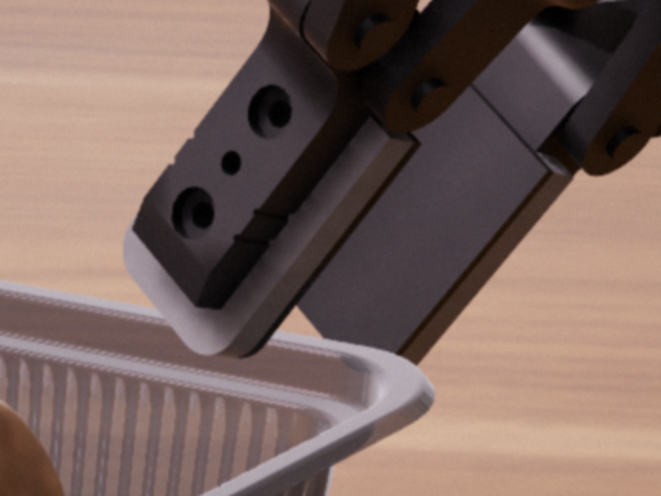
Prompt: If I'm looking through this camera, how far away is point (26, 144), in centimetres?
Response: It's 68.4 cm away.

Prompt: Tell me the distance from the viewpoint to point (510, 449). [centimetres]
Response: It's roughly 54.4 cm from the lens.

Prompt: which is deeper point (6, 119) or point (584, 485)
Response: Point (6, 119), by depth.

